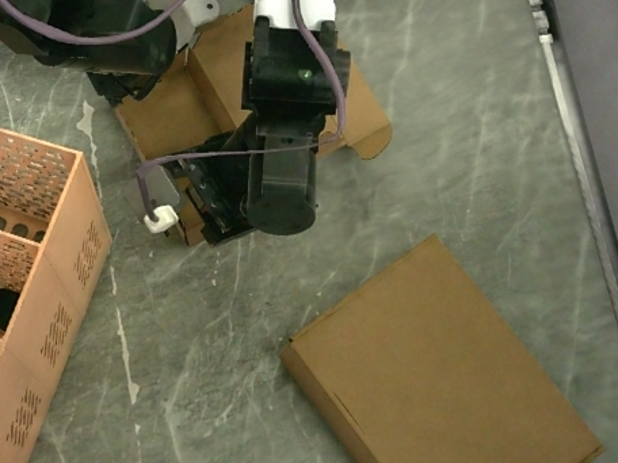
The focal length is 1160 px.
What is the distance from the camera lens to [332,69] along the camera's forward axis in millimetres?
873

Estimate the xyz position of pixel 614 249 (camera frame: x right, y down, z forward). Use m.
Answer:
(0.338, 0.020, 1.285)

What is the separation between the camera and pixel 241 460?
44.94 inches

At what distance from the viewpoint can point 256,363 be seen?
3.835 feet

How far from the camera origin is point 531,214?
123.4cm

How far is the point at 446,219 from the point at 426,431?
0.239 meters

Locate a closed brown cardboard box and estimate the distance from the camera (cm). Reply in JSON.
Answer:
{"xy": [428, 358], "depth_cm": 112.1}

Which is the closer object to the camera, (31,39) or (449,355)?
(31,39)

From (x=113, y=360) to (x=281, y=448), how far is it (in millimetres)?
190

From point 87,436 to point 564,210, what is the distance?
549 millimetres

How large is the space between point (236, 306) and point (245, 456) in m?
0.152

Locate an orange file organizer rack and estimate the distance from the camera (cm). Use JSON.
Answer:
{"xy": [0, 460], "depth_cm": 99.8}

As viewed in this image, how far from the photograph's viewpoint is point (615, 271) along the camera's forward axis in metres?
1.279

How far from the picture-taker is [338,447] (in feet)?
3.780

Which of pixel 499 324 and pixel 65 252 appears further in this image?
pixel 499 324

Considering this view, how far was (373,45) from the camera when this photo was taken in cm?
127.5

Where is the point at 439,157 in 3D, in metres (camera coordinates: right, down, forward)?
(0.141, -0.079, 1.244)

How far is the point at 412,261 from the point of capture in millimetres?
1145

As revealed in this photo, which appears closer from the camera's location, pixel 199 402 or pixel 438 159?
pixel 199 402
